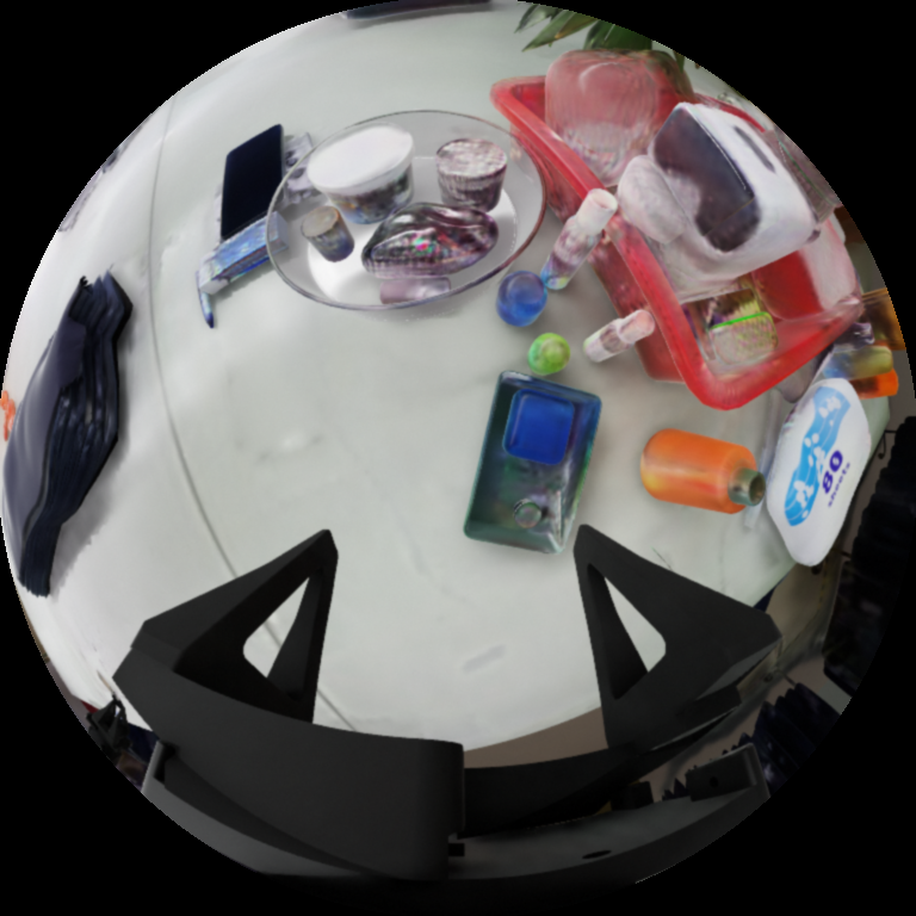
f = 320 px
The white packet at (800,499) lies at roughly 17.7 cm from the camera.
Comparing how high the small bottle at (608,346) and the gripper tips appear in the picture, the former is higher.
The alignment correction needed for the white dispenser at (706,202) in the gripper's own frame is 11.7 cm to the right and 14.6 cm up.
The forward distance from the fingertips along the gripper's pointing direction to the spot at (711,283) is 8.0 cm.
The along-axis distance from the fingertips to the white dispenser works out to 4.4 cm.
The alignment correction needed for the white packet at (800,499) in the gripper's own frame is 33.5 cm to the right and 4.0 cm down.
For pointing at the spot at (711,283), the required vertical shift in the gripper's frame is up.
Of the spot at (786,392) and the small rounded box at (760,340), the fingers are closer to the small rounded box at (760,340).
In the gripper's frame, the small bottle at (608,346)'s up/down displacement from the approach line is 5.7 cm up.
